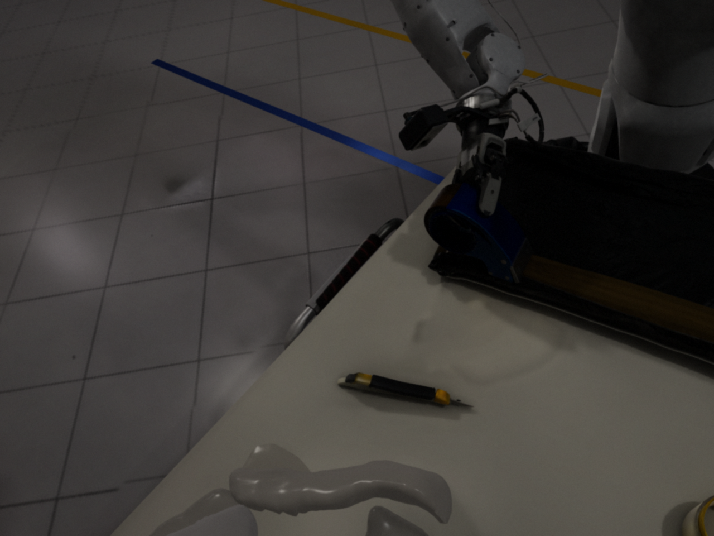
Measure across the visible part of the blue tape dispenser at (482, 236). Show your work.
Actual span ≈ 8.0 cm
Endpoints: (472, 256), (501, 204)
Span in pixels = sqrt((501 - 472)^2 + (256 - 204)^2) = 60 px
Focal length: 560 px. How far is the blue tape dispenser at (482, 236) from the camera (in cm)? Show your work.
Distance from the camera = focal length * actual span / span in pixels = 560 * 8.0 / 60 = 74.7 cm
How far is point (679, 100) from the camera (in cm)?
99.8
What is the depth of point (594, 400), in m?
0.708
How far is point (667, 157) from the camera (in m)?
1.110
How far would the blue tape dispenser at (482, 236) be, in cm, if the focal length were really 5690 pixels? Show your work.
Distance from the camera = focal length * actual span / span in pixels = 5690 * 8.0 / 60 = 758.7 cm
